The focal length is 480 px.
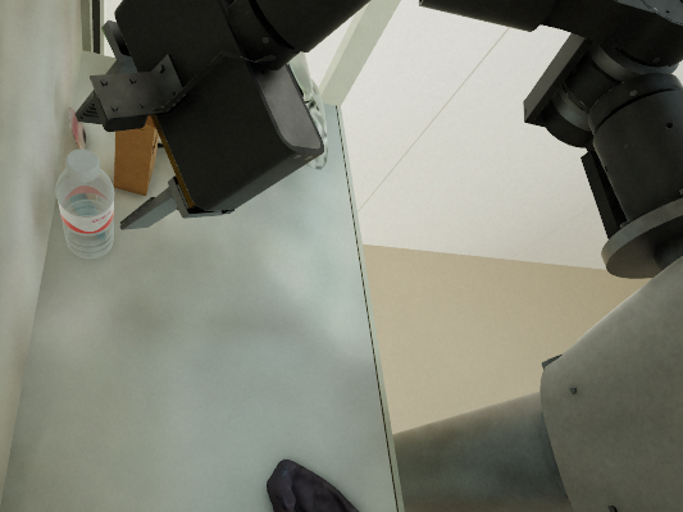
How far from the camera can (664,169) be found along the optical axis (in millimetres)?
483

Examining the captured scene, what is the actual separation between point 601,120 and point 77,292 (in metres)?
0.671

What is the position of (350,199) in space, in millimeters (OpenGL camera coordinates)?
(15, 105, -882)

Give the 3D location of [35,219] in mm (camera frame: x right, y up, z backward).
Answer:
(-351, 42, -527)

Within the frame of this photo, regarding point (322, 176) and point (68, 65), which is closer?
point (68, 65)

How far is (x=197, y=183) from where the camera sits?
0.893 ft

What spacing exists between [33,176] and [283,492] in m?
0.469

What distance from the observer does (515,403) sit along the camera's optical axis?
62.9cm

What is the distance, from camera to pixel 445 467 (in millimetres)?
692

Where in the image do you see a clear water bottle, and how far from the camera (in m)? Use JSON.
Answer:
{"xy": [82, 216], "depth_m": 0.506}

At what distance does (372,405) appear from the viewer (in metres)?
0.712

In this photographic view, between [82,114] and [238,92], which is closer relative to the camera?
[238,92]

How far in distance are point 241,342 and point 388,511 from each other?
0.997 ft

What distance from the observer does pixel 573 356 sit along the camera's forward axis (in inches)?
19.83

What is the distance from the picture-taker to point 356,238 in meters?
0.846

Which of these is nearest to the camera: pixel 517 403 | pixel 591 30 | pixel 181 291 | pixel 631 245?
pixel 631 245

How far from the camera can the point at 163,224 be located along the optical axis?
2.312ft

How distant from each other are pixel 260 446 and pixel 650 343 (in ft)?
1.483
